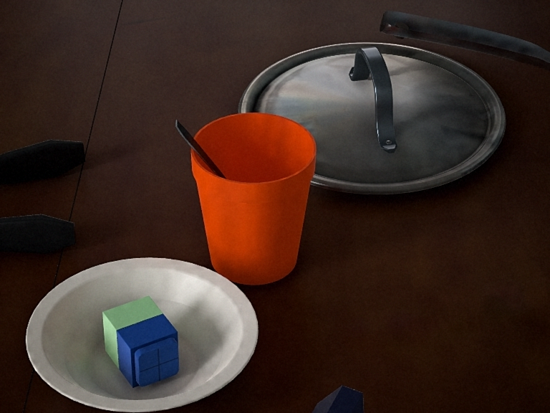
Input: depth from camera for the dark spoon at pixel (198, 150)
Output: 105 cm
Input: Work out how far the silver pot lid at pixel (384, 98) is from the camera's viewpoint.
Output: 118 cm
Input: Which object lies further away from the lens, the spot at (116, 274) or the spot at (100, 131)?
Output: the spot at (100, 131)
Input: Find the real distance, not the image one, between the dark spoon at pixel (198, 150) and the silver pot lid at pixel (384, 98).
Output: 19 cm
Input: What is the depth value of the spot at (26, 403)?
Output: 99 cm
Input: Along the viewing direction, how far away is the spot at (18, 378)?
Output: 101 cm
